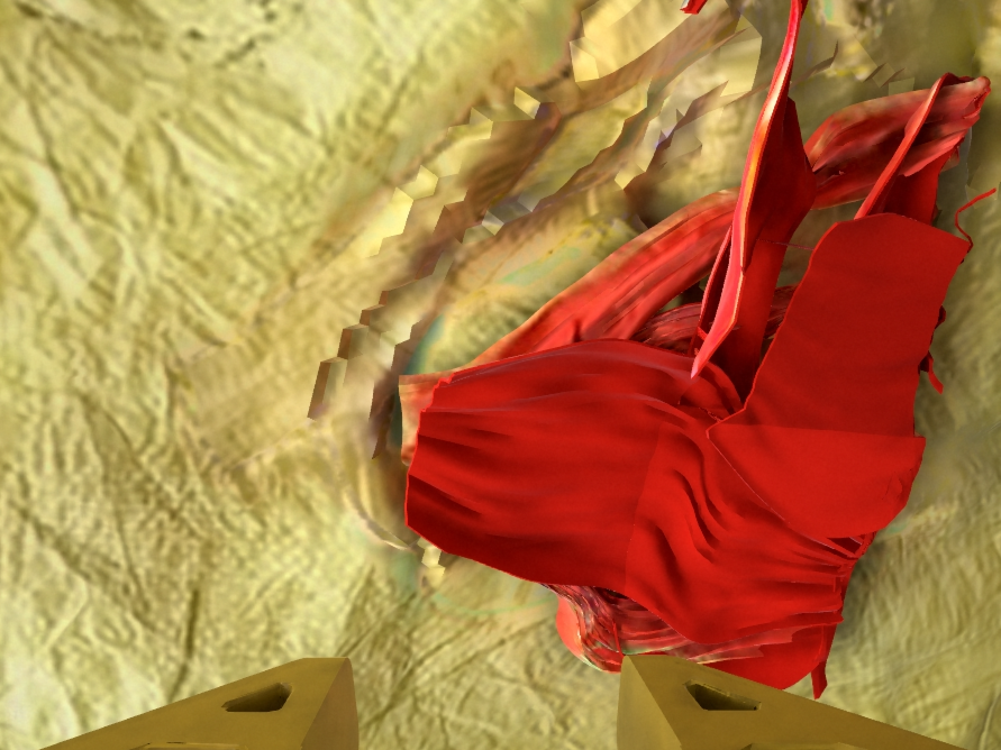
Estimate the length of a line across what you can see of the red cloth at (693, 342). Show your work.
Physical span ≈ 13.5 cm
Edges: (565, 643), (795, 107)
Apparent span = √((795 − 565)² + (643 − 107)²) = 583 px
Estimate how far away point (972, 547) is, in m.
0.250
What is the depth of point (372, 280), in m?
0.184
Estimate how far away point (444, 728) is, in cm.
23.6
